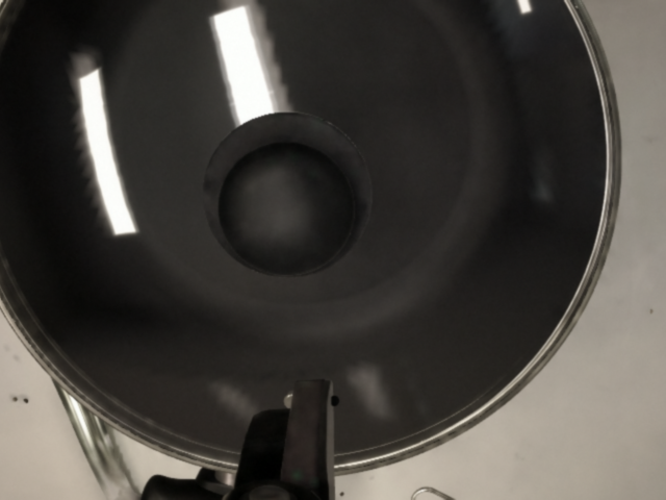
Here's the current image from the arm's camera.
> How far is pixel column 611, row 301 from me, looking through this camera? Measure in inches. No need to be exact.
19 inches
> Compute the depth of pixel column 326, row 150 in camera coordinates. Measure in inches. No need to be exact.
13 inches
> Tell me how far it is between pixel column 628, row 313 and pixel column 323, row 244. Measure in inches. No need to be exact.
9 inches
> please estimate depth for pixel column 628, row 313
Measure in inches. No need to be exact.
19 inches
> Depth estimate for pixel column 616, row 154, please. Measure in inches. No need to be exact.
14 inches
